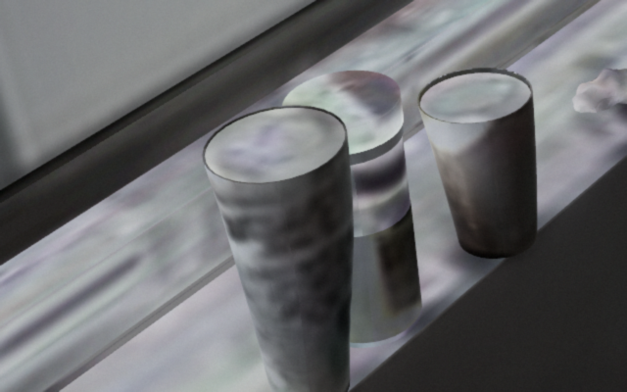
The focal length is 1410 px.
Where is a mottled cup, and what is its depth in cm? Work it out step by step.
Location: (272, 171)
Edges: (233, 256), (353, 245)
Span in pixels = √((353 - 233)² + (256 - 245)²) = 121 px
Real span ≈ 6.2 cm
Distance = focal length × real span / span in pixels = 1410 × 6.2 / 121 = 72.2 cm
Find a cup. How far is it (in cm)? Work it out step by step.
Location: (480, 168)
Edges: (473, 67), (484, 257)
Span in pixels = √((484 - 473)² + (257 - 67)²) = 190 px
Real span ≈ 11.9 cm
Distance = focal length × real span / span in pixels = 1410 × 11.9 / 190 = 88.3 cm
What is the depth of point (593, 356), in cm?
99.9
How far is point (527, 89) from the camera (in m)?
0.85
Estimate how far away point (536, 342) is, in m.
0.94
